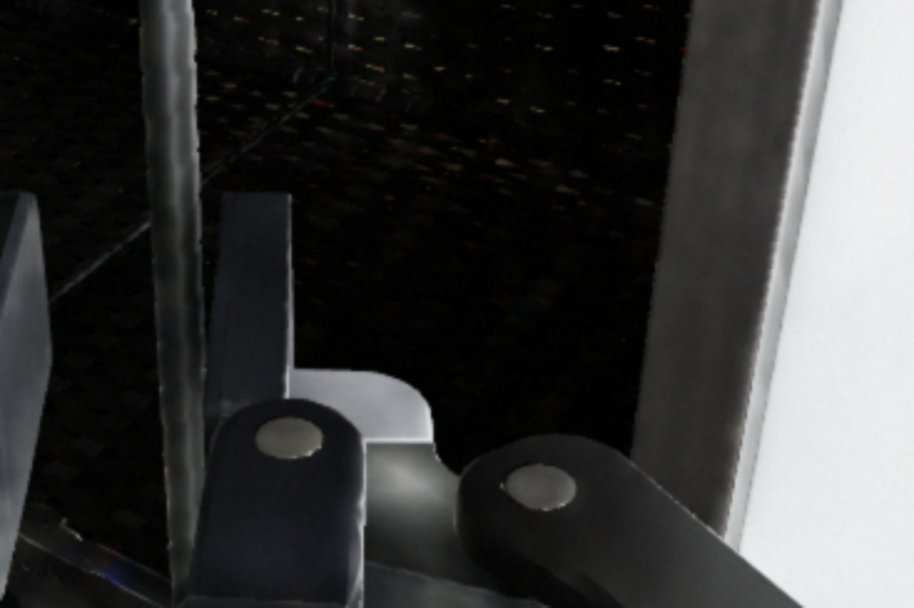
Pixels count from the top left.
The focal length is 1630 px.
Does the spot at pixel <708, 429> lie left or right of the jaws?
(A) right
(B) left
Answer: A
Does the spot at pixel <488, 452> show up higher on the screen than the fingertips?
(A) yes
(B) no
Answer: B
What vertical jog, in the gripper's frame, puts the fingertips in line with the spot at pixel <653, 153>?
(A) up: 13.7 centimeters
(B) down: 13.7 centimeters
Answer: B
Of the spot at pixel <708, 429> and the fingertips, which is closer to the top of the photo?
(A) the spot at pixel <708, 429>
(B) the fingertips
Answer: B
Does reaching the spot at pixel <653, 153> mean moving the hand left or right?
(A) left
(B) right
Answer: B
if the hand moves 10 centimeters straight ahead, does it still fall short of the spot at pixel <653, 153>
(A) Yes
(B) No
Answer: A
